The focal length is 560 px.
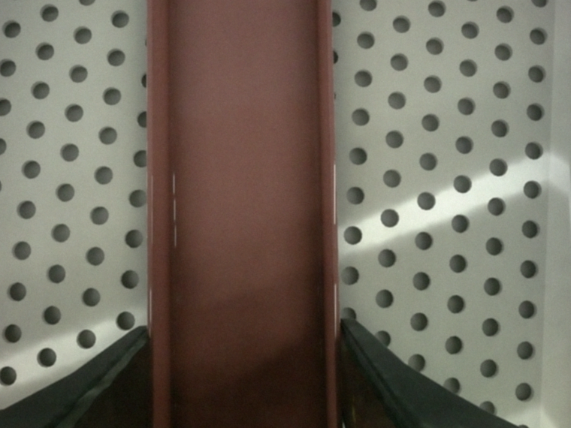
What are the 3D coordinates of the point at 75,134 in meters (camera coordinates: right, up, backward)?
(-0.063, 0.024, -0.168)

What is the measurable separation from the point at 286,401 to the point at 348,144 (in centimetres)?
7.6

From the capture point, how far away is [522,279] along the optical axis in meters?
0.168

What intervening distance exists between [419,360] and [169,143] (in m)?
0.098

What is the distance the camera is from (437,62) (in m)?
0.173

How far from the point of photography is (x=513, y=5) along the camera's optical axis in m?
0.176

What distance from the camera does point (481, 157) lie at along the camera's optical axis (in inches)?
6.74

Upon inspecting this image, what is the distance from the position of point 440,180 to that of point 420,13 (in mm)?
52

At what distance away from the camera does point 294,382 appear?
15.4 cm

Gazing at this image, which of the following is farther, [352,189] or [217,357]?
[352,189]

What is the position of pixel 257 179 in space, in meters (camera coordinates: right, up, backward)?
(-0.008, 0.010, -0.158)

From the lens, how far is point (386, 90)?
172 millimetres

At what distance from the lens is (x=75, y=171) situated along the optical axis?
0.167 meters

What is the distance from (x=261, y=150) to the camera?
0.159 metres

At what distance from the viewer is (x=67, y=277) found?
0.540 ft

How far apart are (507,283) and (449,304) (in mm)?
18

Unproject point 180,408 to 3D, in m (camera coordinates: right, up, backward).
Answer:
(-0.029, -0.053, -0.153)

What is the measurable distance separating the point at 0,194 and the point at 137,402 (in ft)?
0.270

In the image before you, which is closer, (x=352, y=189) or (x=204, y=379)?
(x=204, y=379)

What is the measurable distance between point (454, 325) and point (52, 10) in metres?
0.157
